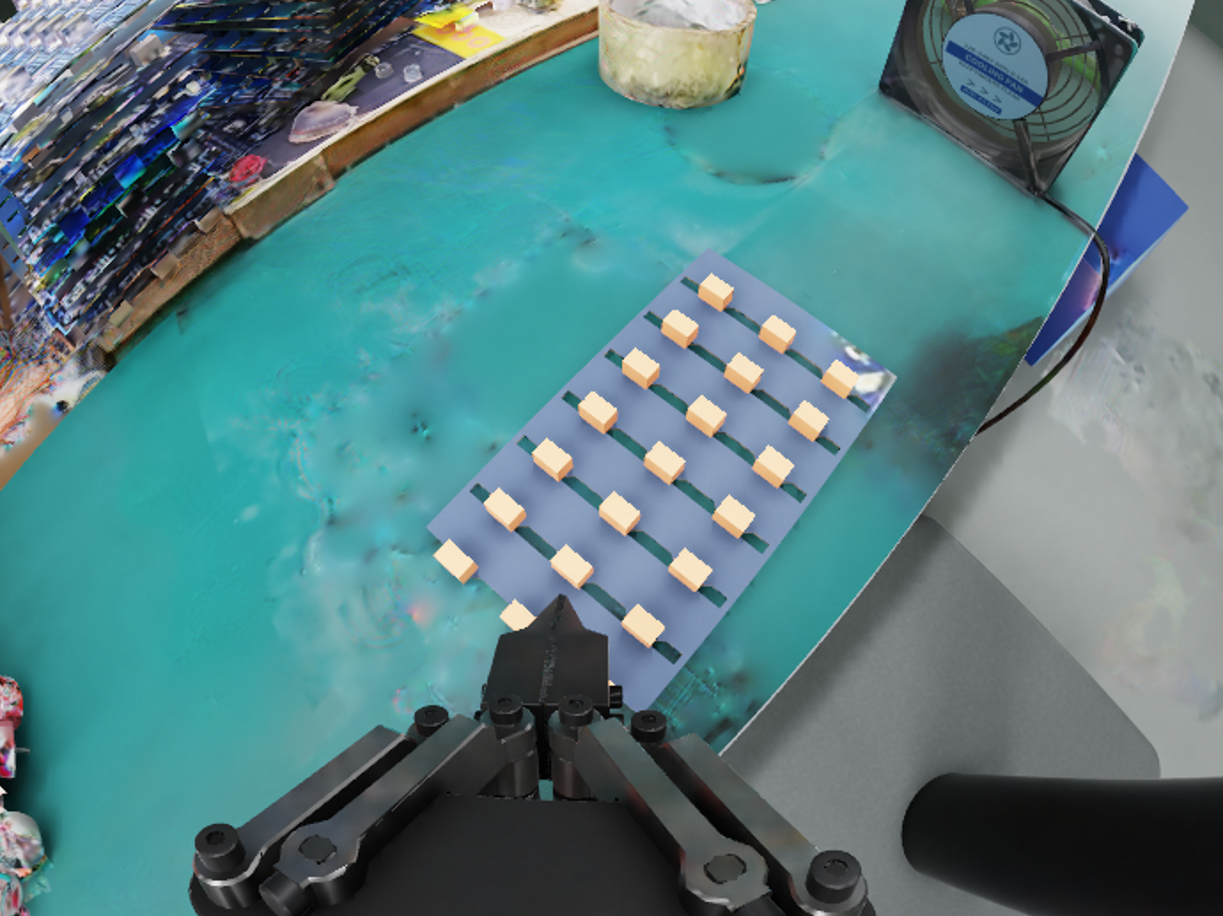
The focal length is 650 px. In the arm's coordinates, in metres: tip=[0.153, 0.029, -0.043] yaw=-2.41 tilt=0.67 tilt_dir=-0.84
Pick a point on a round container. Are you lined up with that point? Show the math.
Round container: at (663, 48)
Going straight down, the gripper lands at: (569, 615)
Offset right in the image ≈ 0.042 m
Offset up in the image ≈ 0.264 m
Image right, in the arm's axes = (cos(yaw), sin(yaw)) = (cos(-2.41), sin(-2.41)) = (-0.744, -0.668)
Image up, in the arm's axes = (-sin(yaw), cos(yaw)) = (0.668, -0.744)
Move = offset right * image right + offset up * image up = 0.042 * (-0.744, -0.668) + 0.264 * (0.668, -0.744) = (0.145, -0.224) m
Target = tip + move = (0.153, 0.029) + (0.145, -0.224) = (0.298, -0.195) m
Length of the move = sqrt(0.145^2 + (-0.224)^2) = 0.267 m
Lined up (within 0.02 m)? 0.267 >= 0.02, so no
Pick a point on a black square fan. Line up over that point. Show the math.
Black square fan: at (1028, 68)
Going straight down, the gripper lands at: (569, 615)
Offset right in the image ≈ 0.232 m
Offset up in the image ≈ 0.250 m
Image right, in the arm's axes = (cos(yaw), sin(yaw)) = (cos(-2.41), sin(-2.41)) = (-0.744, -0.668)
Image up, in the arm's axes = (-sin(yaw), cos(yaw)) = (0.668, -0.744)
Move = offset right * image right + offset up * image up = 0.232 * (-0.744, -0.668) + 0.250 * (0.668, -0.744) = (-0.006, -0.341) m
Target = tip + move = (0.153, 0.029) + (-0.006, -0.341) = (0.147, -0.312) m
Length of the move = sqrt((-0.006)^2 + (-0.341)^2) = 0.341 m
Lined up before moving (within 0.02 m)? 0.341 >= 0.02, so no
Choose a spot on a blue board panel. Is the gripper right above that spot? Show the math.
Blue board panel: at (619, 481)
Going straight down, the gripper lands at: (569, 615)
Offset right in the image ≈ 0.017 m
Offset up in the image ≈ 0.047 m
Image right, in the arm's axes = (cos(yaw), sin(yaw)) = (cos(-2.41), sin(-2.41)) = (-0.744, -0.668)
Image up, in the arm's axes = (-sin(yaw), cos(yaw)) = (0.668, -0.744)
Move = offset right * image right + offset up * image up = 0.017 * (-0.744, -0.668) + 0.047 * (0.668, -0.744) = (0.019, -0.046) m
Target = tip + move = (0.153, 0.029) + (0.019, -0.046) = (0.172, -0.017) m
Length of the move = sqrt(0.019^2 + (-0.046)^2) = 0.050 m
Lined up (within 0.02 m)? 0.050 >= 0.02, so no
